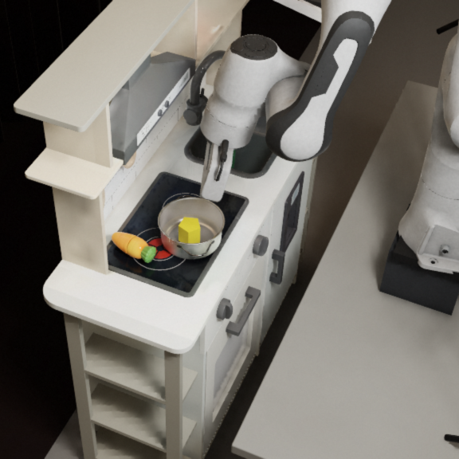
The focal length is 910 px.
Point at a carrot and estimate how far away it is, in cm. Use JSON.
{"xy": [139, 251], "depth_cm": 162.3}
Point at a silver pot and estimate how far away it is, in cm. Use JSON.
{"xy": [213, 226], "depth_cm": 169.9}
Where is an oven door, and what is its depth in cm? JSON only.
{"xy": [224, 358], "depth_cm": 188.1}
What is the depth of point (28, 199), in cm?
255.1
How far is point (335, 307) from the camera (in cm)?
172.8
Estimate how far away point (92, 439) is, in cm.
188.5
